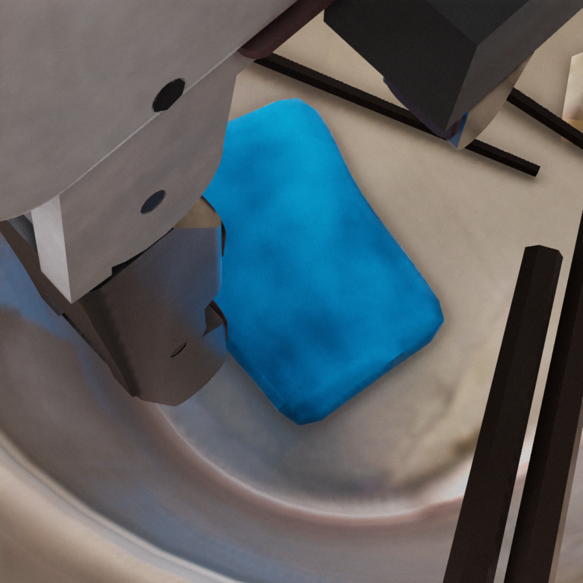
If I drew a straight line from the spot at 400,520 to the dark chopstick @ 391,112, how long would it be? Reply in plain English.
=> Roughly 0.153 m in a straight line.
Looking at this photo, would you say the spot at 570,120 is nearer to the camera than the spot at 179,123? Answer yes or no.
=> No
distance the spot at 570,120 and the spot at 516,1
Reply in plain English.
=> Looks like 0.257 m.
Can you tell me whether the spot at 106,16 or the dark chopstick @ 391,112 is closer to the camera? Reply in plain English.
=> Going with the spot at 106,16.
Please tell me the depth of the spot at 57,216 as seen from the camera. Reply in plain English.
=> The camera is 0.119 m from the spot at 57,216.
